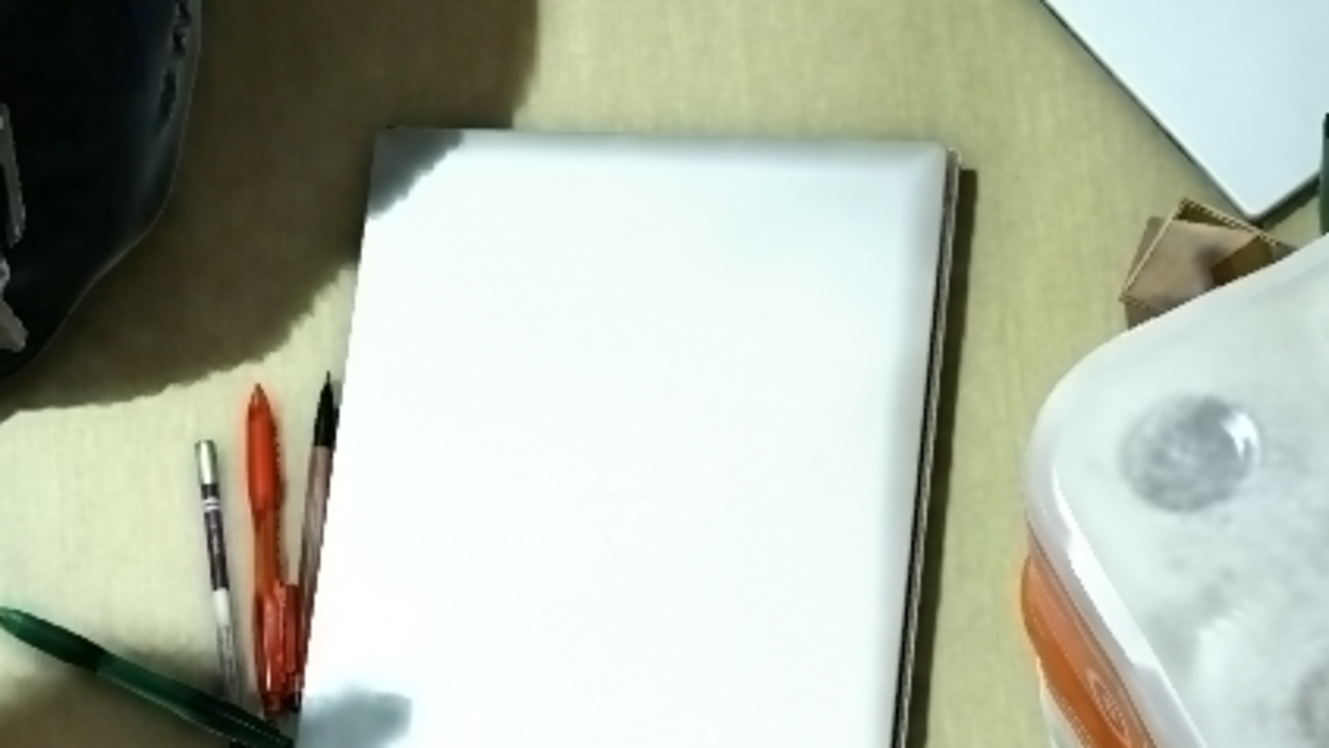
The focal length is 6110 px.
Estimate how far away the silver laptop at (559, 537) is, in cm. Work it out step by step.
Real size ≈ 23.3 cm
Endpoints: (327, 515), (919, 571)
Apparent size = sqrt((919 - 327)^2 + (571 - 515)^2) = 595 px
Distance from the camera = focal length * real size / apparent size = 6110 * 23.3 / 595 = 239.3 cm
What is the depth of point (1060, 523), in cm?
203.3
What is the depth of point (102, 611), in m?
2.420
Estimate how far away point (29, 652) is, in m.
2.419
